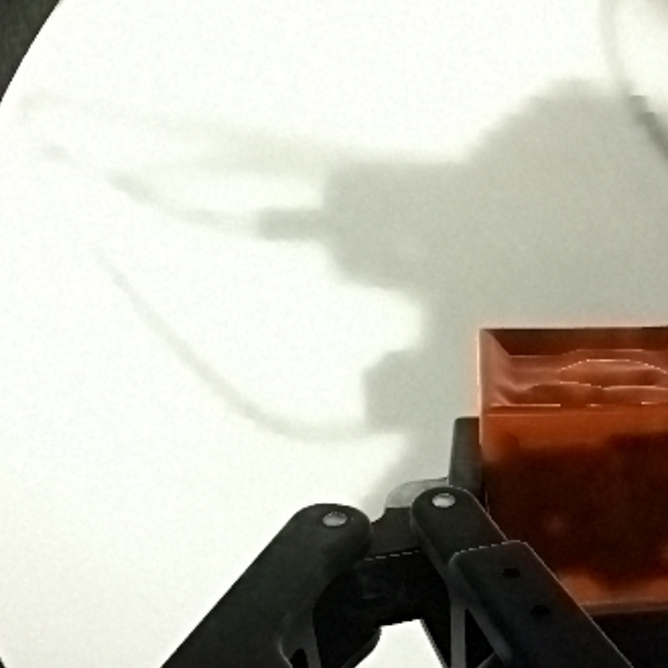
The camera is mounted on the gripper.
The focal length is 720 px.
(1) Can you tell if the point at (431, 573) is more than 20 centimetres away from the camera? True or false?
Solution: False.
(2) Tell me the distance from the camera to the point at (484, 191). Round it.
Solution: ~29 centimetres.
(3) How far from the point at (431, 573) is the point at (277, 269)? Round it.
Solution: ~21 centimetres.
(4) Depth estimate for the point at (55, 411), please. Round it.
Solution: ~35 centimetres.
(5) which is deeper the point at (277, 269) or the point at (630, 478)
Solution: The point at (277, 269).
